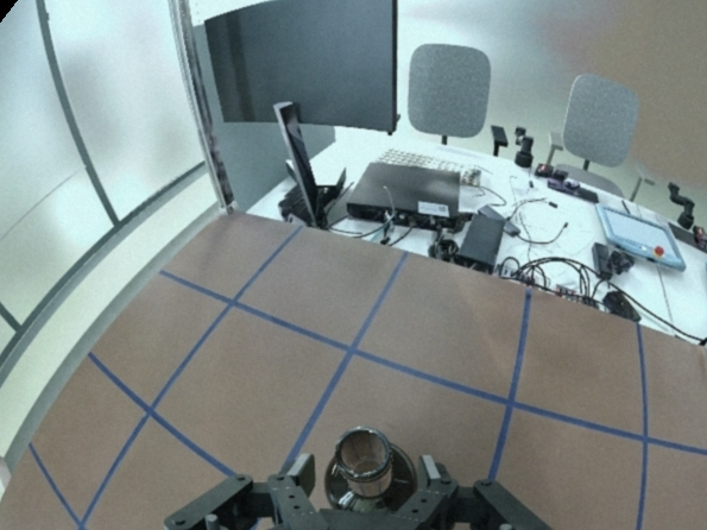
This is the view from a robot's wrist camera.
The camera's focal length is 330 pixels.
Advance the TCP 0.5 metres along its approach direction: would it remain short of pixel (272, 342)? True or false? False.
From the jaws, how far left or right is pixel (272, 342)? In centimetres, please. From here, 16.0 centimetres left.
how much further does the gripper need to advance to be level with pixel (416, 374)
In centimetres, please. Approx. 26.9 centimetres.
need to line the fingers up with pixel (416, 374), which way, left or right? Pixel (416, 374)? right.
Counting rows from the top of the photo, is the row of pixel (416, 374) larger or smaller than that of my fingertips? The row number is smaller for pixel (416, 374).
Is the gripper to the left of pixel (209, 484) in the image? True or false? False.
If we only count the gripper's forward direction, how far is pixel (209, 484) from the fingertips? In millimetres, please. Looks like 173 millimetres.
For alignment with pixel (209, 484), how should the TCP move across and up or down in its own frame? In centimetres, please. Move the gripper 21.4 centimetres left and 11.6 centimetres down.
